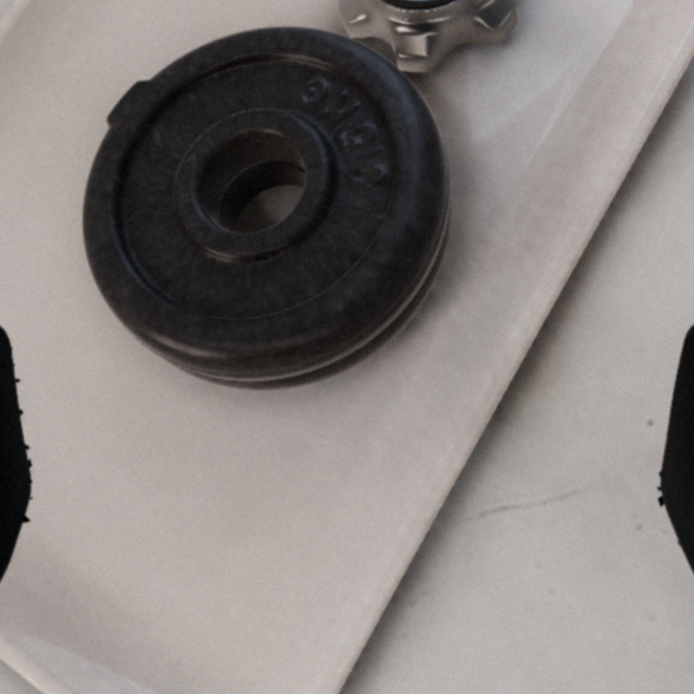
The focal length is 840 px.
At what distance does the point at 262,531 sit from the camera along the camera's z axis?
0.208m

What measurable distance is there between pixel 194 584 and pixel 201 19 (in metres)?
0.169

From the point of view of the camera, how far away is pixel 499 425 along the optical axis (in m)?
0.208

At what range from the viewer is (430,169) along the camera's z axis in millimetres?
194

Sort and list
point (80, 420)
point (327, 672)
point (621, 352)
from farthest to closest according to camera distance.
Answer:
point (80, 420) → point (621, 352) → point (327, 672)

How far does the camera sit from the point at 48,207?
0.251 m

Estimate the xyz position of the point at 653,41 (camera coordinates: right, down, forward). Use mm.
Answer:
(81, -80, 220)

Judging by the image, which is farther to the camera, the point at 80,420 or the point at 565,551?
the point at 80,420

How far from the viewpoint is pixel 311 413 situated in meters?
0.214

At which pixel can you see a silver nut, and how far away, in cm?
[436, 33], 22.7 cm

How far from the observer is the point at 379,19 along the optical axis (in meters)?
0.232

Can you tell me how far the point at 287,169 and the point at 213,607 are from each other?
11.4 centimetres

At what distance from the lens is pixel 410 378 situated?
0.211 metres

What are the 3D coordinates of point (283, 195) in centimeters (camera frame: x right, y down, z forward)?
(-1.8, -4.2, 23.5)

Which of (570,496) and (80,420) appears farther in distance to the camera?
(80,420)

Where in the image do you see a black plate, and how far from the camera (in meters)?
(348, 115), 0.205 meters

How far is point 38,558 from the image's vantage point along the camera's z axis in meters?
0.219

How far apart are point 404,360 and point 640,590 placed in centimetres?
7.7

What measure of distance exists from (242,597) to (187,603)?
14 millimetres
